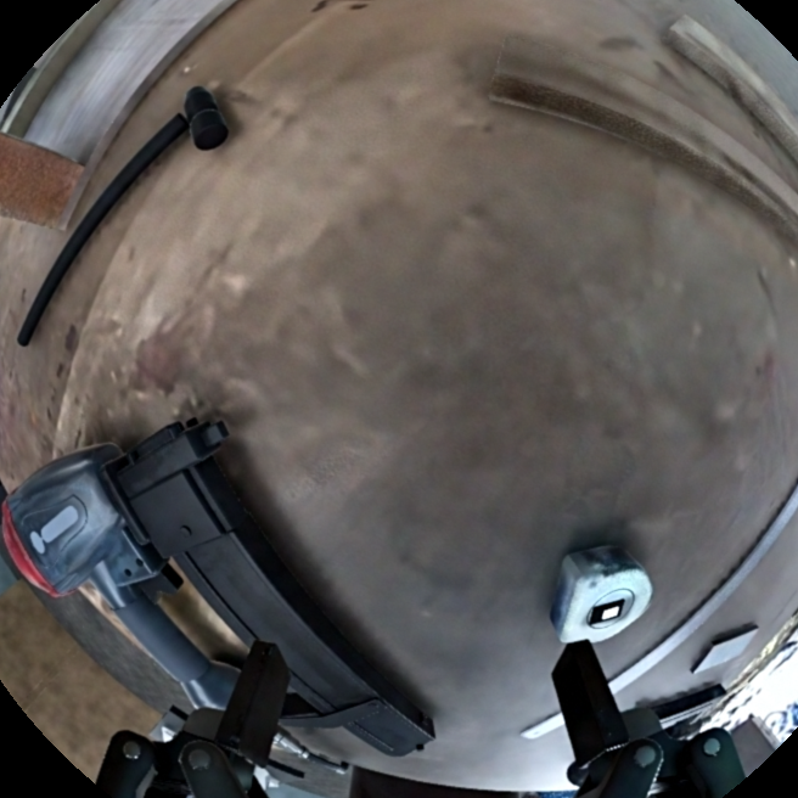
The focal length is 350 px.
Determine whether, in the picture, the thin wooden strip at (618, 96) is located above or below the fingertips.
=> above
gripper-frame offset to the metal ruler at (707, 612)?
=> 10.7 inches right, 6.0 inches down, 2.7 inches forward
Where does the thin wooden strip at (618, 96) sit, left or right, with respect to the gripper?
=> right
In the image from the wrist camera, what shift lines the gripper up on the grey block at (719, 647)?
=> 13.2 inches right, 8.9 inches down
